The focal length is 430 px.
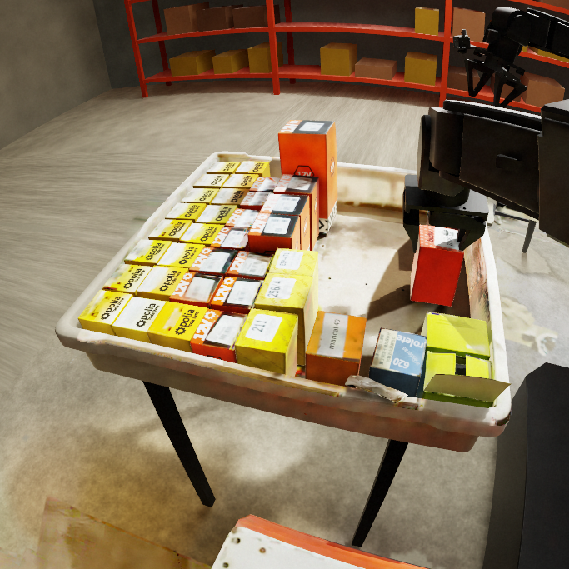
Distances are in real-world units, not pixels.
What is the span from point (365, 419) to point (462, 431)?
108 mm

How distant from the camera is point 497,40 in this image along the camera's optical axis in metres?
0.651

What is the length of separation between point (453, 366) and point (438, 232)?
0.741 feet

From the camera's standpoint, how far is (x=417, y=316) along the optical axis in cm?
58.6

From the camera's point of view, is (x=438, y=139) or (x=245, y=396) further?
(x=245, y=396)

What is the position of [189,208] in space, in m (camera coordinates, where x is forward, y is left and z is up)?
(0.679, 0.153, 0.125)

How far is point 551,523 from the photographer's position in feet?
2.108

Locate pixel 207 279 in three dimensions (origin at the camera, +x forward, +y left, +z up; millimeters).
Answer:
(536, 98, 7)

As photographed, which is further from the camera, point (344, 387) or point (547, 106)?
point (344, 387)

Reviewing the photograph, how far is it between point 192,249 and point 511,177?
42.4 cm

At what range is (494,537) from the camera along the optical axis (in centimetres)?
77.0

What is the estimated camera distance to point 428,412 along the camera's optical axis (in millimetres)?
378

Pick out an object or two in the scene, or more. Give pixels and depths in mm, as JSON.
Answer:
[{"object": "red box", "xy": [431, 268], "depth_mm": 558}, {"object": "yellow white box", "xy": [142, 250], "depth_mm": 593}]

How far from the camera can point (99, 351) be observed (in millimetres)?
478

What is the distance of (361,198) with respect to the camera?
83.1 cm

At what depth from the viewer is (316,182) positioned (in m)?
0.676

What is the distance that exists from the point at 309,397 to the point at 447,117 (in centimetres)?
30.2

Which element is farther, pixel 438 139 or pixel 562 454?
pixel 562 454
